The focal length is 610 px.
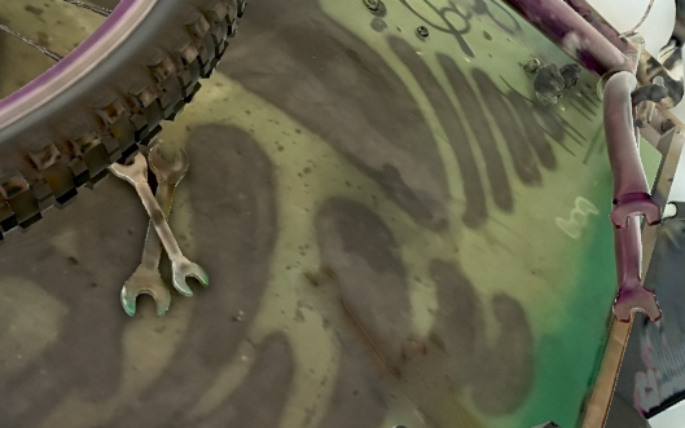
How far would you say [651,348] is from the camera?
1.27 metres

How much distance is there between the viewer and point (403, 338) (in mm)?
533

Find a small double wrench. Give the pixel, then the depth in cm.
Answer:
[183,267], 45.3 cm

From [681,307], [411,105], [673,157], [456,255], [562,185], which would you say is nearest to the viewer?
[456,255]

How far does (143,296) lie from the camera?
1.434ft

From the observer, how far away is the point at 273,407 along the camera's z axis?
0.44 m

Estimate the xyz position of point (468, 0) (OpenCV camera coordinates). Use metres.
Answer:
(0.172, -0.295, 0.923)

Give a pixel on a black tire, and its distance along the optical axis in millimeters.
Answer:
(180, 0), 339 millimeters

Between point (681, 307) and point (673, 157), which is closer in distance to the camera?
point (673, 157)

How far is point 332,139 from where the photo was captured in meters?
0.63

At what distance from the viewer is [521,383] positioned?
1.868 ft

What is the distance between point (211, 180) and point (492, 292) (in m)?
0.30

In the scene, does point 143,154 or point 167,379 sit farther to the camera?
point 143,154

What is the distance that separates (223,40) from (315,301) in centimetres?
23.6

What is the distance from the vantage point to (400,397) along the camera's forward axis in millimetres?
497

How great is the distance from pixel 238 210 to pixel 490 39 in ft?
1.71

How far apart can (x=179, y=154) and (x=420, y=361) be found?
27.4 cm

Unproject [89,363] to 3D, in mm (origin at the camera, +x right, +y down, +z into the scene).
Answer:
(-172, 102, 391)

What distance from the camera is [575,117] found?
88.7cm
